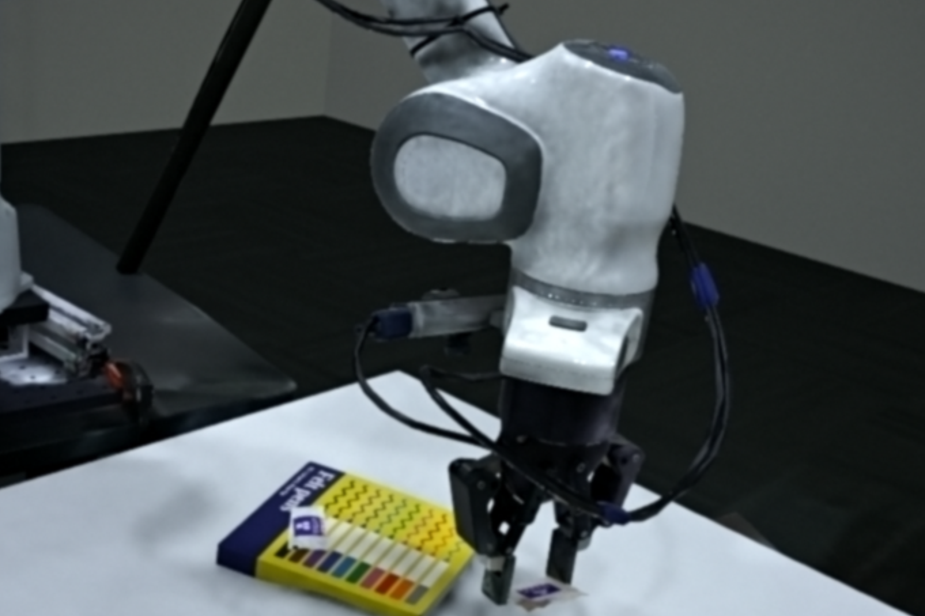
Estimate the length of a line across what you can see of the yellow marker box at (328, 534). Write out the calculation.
Actual size ≈ 16.8 cm
Opposite edges: (254, 510), (458, 578)
Apparent size = √((458 − 254)² + (578 − 510)²) = 215 px
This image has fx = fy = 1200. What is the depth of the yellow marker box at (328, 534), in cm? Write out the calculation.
Distance from the camera = focal length × actual size ÷ apparent size = 1200 × 16.8 ÷ 215 = 93.8 cm
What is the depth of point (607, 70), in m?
0.654
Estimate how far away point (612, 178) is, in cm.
66.3
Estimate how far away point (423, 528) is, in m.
0.949
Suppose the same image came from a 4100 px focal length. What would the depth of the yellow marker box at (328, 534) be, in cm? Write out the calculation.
Distance from the camera = focal length × actual size ÷ apparent size = 4100 × 16.8 ÷ 215 = 320.4 cm
